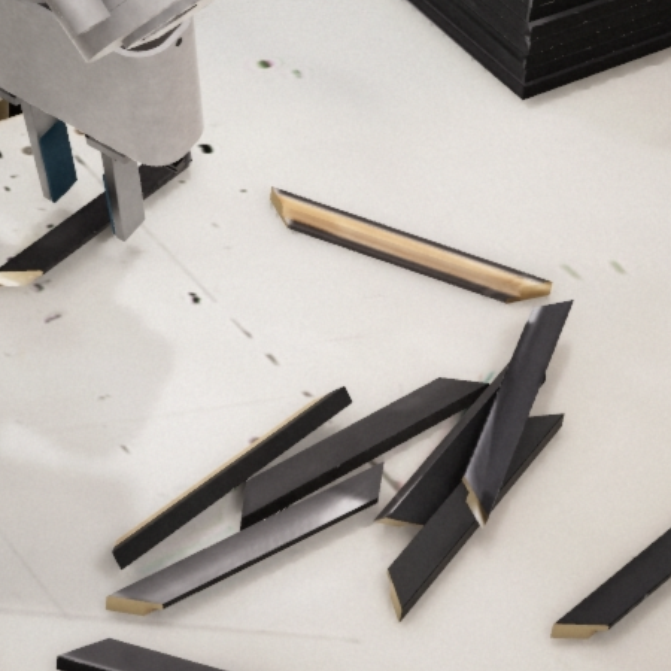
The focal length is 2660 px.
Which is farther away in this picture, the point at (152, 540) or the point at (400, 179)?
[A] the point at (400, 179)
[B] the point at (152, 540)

[A] the point at (400, 179)

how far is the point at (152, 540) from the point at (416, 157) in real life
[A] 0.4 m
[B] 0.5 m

[A] 0.4 m

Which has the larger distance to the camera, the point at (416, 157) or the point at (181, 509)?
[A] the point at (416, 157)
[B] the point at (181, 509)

[A] the point at (416, 157)

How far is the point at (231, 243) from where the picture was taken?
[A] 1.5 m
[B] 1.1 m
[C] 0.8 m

[A] 1.5 m

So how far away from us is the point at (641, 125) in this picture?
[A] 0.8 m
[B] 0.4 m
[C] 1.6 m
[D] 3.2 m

[C] 1.6 m

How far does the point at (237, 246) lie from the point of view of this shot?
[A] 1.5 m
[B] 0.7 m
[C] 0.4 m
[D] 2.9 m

[A] 1.5 m

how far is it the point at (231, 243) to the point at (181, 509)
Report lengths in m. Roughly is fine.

0.2 m

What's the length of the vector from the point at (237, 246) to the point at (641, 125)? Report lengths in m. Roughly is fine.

0.3 m

